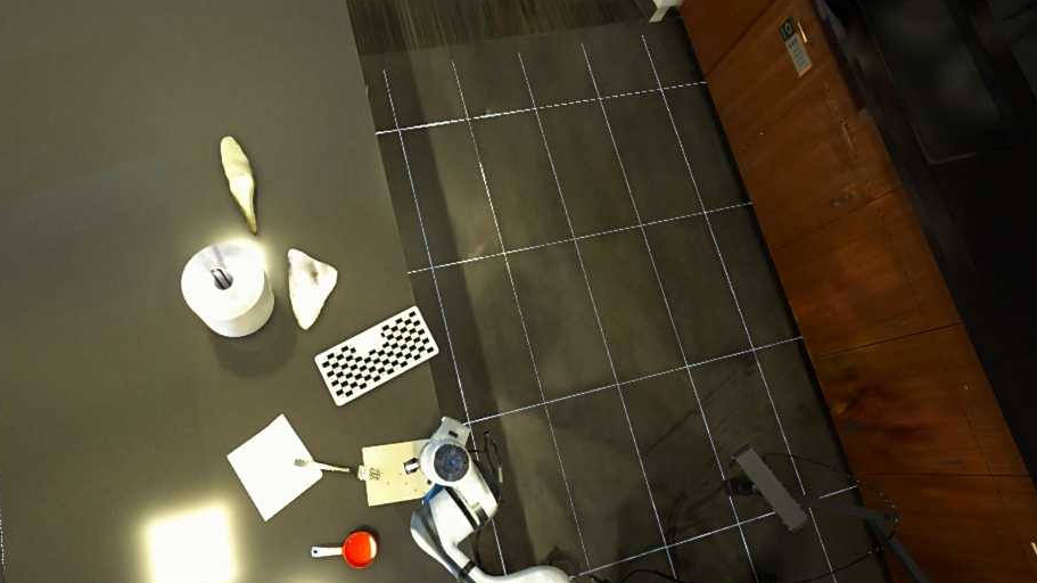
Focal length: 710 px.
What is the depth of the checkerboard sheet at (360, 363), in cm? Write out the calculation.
True span ≈ 27.4 cm
Edges: (325, 382), (427, 329)
Span in pixels = √((427 - 325)² + (382 - 329)²) = 115 px
Depth = focal length × true span / span in pixels = 710 × 27.4 / 115 = 169.2 cm
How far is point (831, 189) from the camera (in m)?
2.538
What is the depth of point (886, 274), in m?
2.368
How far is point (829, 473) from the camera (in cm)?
279.0
